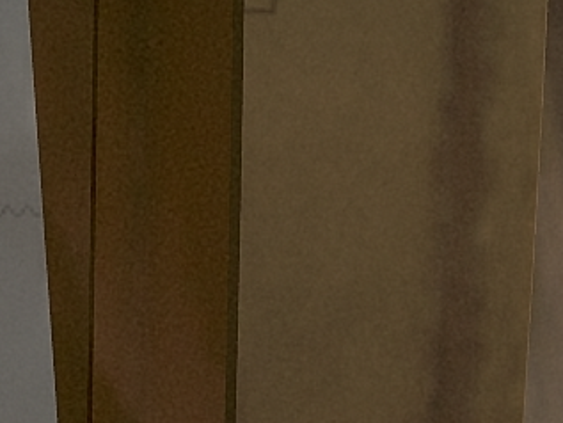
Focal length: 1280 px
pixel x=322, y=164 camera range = 79 mm
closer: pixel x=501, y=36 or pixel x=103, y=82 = pixel x=501, y=36
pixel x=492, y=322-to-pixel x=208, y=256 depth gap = 47 mm
